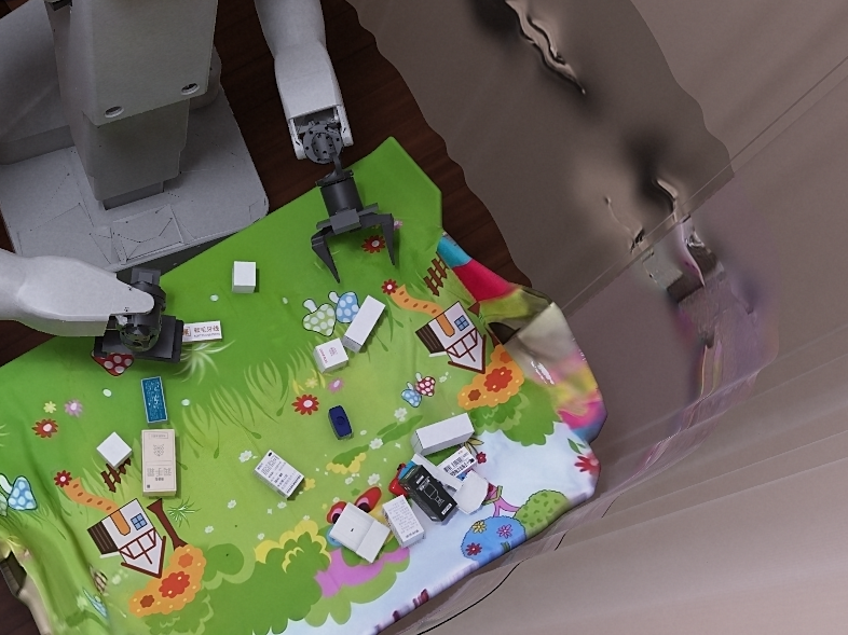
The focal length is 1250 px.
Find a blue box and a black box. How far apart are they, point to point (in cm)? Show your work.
Blue box: at (158, 405), depth ≈ 194.6 cm
Black box: at (416, 474), depth ≈ 192.6 cm
Offset across the image ≈ 41.5 cm
Depth offset = 194.6 − 192.6 = 2.0 cm
Total distance = √(offset across the image² + depth offset²) = √(41.5² + 2.0²) = 41.5 cm
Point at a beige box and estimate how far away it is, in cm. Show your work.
Position in the image: (164, 439)
Edges: (157, 429), (159, 495)
Span in pixels = √((159 − 157)² + (495 − 429)²) = 66 px
Physical span ≈ 10.2 cm
Depth = focal length × physical span ÷ span in pixels = 1250 × 10.2 ÷ 66 = 193.2 cm
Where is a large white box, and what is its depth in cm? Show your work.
Position in the image: (453, 430)
Edges: (412, 445), (472, 424)
Span in pixels = √((472 − 412)² + (445 − 424)²) = 64 px
Physical span ≈ 10.3 cm
Depth = focal length × physical span ÷ span in pixels = 1250 × 10.3 ÷ 64 = 201.2 cm
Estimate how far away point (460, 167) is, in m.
2.829
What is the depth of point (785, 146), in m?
1.752
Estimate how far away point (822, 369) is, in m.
1.506
